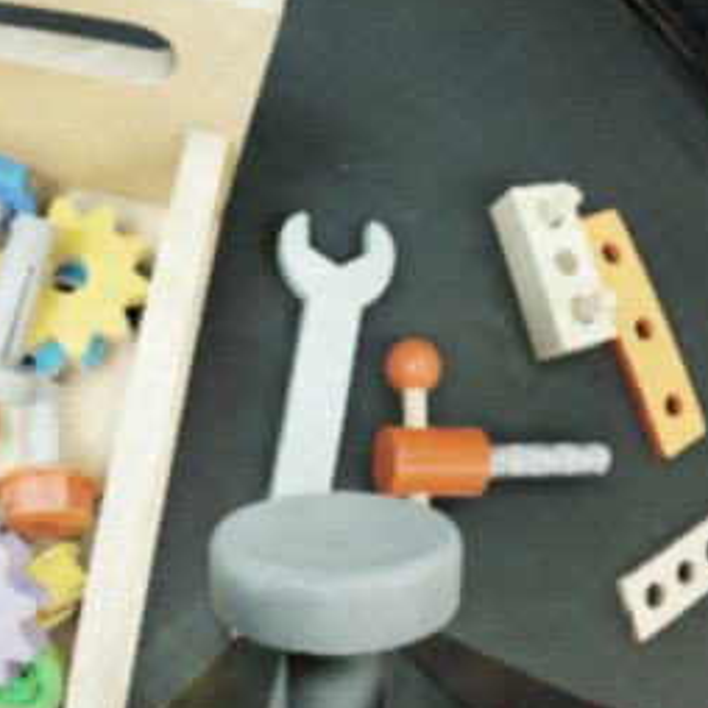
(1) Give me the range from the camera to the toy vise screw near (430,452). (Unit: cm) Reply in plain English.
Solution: I'd estimate 24.0 centimetres.
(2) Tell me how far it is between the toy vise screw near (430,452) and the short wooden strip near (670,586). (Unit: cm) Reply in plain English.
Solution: About 13.8 centimetres, straight-line.
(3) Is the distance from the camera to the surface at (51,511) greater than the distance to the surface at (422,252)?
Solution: No
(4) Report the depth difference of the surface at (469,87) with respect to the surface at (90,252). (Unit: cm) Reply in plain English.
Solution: Close to 9.9 centimetres.
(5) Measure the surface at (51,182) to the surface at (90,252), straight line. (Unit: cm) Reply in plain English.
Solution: Just about 4.1 centimetres.
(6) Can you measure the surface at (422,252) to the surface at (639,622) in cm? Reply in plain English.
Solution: Approximately 18.0 centimetres.
